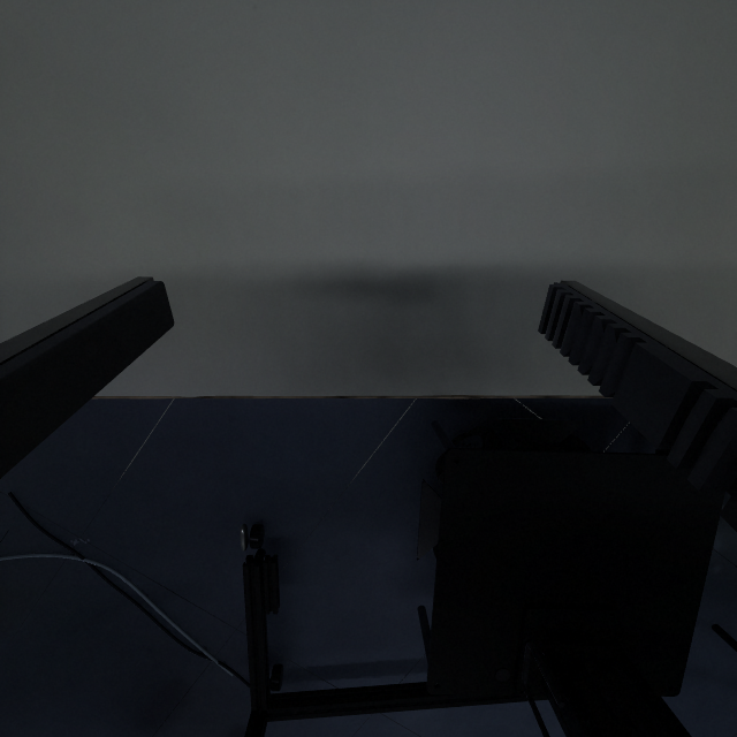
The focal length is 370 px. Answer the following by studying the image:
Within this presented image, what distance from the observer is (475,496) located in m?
0.646

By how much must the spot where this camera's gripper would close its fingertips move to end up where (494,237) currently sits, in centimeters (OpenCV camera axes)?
(5.5, -3.9, 6.3)

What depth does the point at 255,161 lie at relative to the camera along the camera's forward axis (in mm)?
148

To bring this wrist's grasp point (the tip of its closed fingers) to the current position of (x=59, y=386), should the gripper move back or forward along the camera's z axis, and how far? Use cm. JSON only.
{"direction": "back", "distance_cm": 3.4}

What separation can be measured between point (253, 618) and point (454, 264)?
1047 mm

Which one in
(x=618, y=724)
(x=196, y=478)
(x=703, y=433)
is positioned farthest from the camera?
(x=196, y=478)

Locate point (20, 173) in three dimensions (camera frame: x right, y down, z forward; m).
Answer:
(-0.137, -0.077, 0.147)

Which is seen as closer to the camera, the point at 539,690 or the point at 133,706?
the point at 539,690

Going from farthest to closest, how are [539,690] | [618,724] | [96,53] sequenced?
[539,690], [618,724], [96,53]

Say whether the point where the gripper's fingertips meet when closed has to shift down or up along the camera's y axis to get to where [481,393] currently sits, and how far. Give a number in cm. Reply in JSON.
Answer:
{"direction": "down", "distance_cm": 2.7}

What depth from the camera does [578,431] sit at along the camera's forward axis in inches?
38.15

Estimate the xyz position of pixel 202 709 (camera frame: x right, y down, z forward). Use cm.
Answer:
(-49.0, 100.5, 109.5)

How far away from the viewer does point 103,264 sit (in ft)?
0.504

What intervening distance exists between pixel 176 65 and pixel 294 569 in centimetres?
111.1

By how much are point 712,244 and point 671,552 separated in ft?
2.494

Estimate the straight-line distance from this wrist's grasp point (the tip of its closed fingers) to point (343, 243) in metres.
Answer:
0.073

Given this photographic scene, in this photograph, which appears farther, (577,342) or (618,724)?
(618,724)

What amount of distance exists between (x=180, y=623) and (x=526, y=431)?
1071mm

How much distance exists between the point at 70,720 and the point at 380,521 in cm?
110.1

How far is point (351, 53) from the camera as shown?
14.2 cm

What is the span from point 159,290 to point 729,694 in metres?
1.851

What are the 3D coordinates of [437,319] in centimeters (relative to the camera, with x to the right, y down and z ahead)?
(3.0, -2.1, 16.1)

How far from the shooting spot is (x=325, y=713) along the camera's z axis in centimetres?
95.1

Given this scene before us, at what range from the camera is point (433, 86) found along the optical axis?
0.475ft

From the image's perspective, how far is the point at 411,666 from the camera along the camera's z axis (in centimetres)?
108.6

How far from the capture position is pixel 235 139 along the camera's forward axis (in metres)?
0.146

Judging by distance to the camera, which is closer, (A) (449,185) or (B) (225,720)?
(A) (449,185)
